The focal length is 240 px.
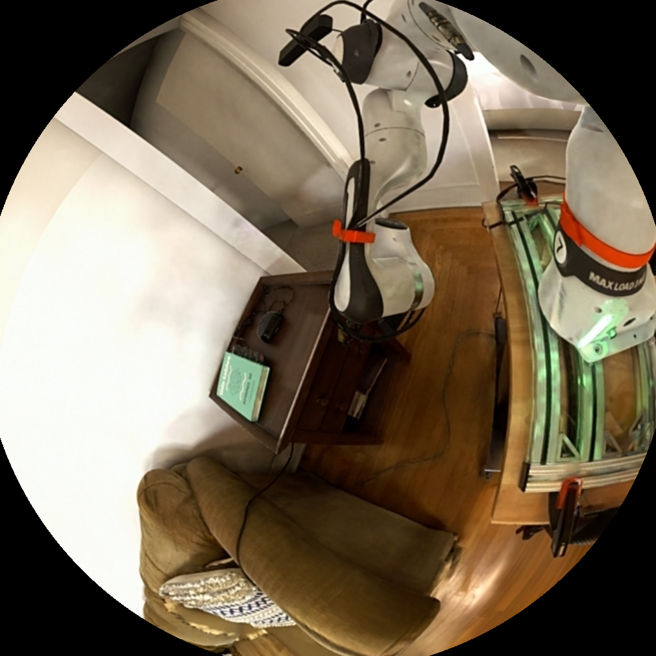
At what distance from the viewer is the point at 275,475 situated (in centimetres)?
87.9

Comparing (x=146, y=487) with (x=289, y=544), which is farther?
(x=146, y=487)

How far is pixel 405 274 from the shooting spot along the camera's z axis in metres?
0.342

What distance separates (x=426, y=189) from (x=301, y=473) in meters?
1.821

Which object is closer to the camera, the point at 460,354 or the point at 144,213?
the point at 144,213

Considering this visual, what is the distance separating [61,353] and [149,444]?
0.448 m

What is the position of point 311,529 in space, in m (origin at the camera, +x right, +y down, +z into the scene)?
(-0.049, 0.607, 0.532)

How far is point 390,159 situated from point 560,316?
316 millimetres

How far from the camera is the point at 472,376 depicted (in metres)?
0.904

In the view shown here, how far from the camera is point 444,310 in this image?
111.0cm

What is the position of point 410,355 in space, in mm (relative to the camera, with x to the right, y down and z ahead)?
(401, 133, 1103)

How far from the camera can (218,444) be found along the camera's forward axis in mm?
851

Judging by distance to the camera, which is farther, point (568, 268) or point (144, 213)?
point (144, 213)

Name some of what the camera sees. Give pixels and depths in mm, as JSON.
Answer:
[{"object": "throw pillow", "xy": [235, 576], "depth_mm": 334}, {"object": "black alarm clock", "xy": [270, 324], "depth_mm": 709}, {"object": "mint green book", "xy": [241, 390], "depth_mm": 657}]

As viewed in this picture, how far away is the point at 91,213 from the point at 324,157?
4.287 ft

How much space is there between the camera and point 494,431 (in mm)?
668

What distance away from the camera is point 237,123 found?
117.9 cm

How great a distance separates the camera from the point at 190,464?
0.657m
